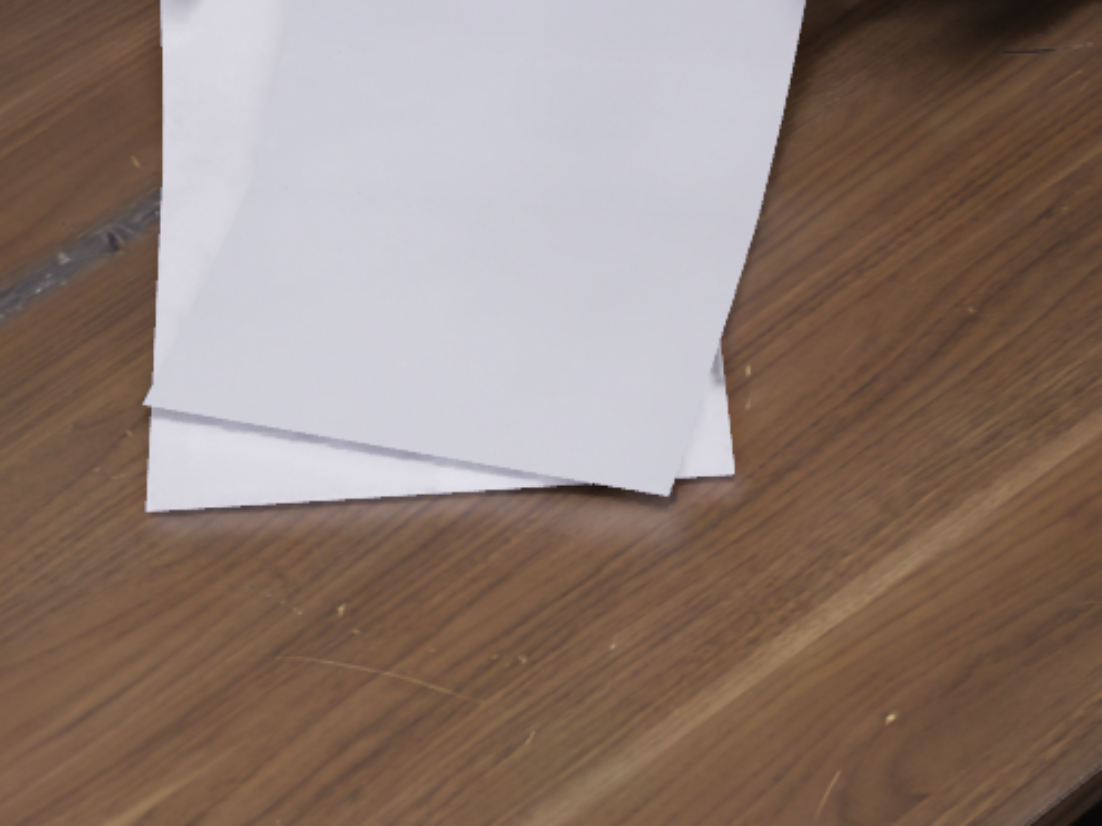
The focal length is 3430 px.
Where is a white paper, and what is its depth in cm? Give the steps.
Position in the image: (597, 110)
Edge pixels: (263, 140), (754, 227)
Size in the image = sqrt((754 - 263)^2 + (227 - 140)^2) = 499 px
True size ≈ 21.3 cm
Distance from the camera = focal length * true size / size in the image = 3430 * 21.3 / 499 = 146.4 cm
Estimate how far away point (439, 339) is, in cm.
138.5
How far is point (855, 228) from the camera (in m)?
1.412
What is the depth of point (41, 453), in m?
1.379
